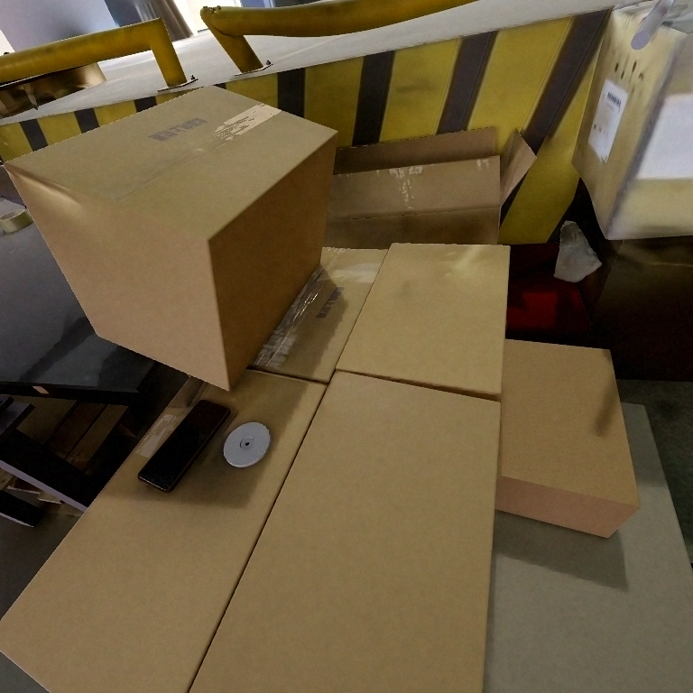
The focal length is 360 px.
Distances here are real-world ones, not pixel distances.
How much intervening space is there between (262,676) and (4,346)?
89.1 centimetres

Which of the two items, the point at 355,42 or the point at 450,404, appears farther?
the point at 355,42

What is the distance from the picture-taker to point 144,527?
52.5 cm

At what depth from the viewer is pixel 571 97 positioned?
3.704ft

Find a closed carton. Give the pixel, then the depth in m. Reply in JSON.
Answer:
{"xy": [190, 252], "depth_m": 0.441}

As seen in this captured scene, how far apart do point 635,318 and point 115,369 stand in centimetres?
142.3

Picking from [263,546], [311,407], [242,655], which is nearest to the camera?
[242,655]

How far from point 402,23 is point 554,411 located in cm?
184.3

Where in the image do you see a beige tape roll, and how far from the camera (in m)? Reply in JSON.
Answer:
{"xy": [11, 222], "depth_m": 1.345}

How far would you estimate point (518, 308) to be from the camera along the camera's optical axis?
1.222m

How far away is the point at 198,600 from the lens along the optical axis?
447mm

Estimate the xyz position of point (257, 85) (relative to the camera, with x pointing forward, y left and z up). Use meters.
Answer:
(1.275, 0.318, 0.936)

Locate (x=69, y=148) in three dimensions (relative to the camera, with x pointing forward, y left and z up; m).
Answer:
(0.493, 0.383, 0.274)

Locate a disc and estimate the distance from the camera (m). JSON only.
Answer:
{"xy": [233, 448], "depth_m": 0.587}

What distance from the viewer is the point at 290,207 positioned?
0.614m

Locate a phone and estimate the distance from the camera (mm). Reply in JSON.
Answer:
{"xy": [164, 476], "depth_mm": 568}

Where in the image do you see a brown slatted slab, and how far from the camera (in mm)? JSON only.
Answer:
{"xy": [93, 441], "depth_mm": 1371}

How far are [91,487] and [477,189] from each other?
1.366m

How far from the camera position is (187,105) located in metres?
0.647

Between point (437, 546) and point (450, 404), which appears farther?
point (450, 404)

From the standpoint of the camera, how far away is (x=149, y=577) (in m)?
0.475

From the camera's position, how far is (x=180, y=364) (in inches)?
26.06
